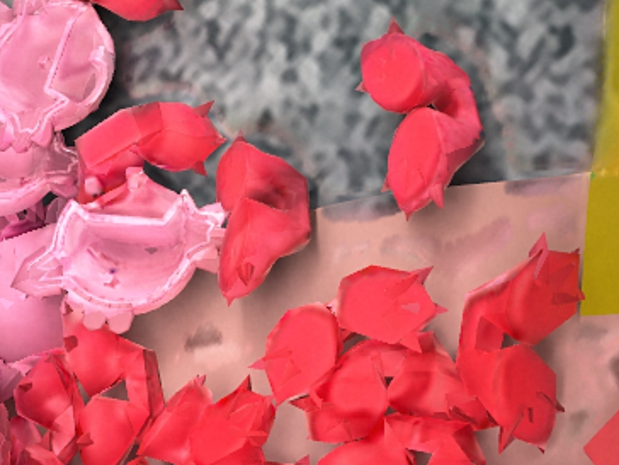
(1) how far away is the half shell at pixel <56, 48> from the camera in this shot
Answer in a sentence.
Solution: The half shell at pixel <56, 48> has a depth from the camera of 37.9 cm.
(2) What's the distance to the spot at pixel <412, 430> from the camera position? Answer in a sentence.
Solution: The camera is separated from the spot at pixel <412, 430> by 31.8 cm.
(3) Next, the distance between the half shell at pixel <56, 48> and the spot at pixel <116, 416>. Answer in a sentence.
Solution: In the real scene, the half shell at pixel <56, 48> and the spot at pixel <116, 416> are separated by 8.0 cm, point to point.
